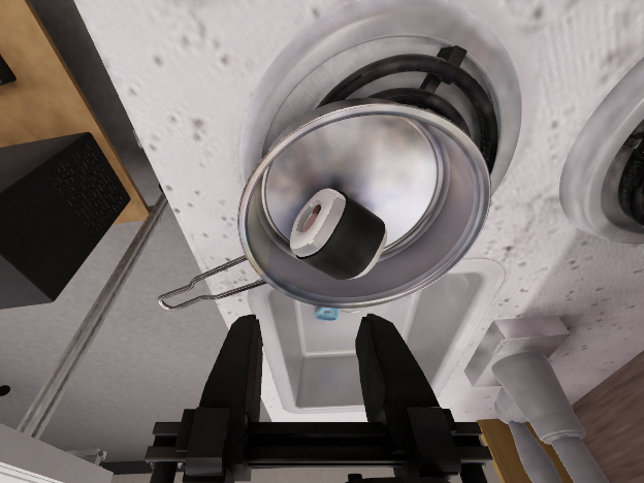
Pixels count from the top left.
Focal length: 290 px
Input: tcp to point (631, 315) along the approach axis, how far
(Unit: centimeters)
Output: Looks like 7.0 centimeters.
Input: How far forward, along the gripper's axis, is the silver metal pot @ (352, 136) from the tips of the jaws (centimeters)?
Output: Still 5.2 centimeters.
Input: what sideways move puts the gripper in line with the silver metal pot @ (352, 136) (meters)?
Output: 0.017 meters right or so.
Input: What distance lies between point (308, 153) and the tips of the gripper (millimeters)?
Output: Around 73 millimeters, I'd say.
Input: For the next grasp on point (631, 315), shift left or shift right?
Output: Point (631, 315)? right.
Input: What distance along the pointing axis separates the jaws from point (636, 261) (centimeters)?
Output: Estimated 7.1 centimeters.
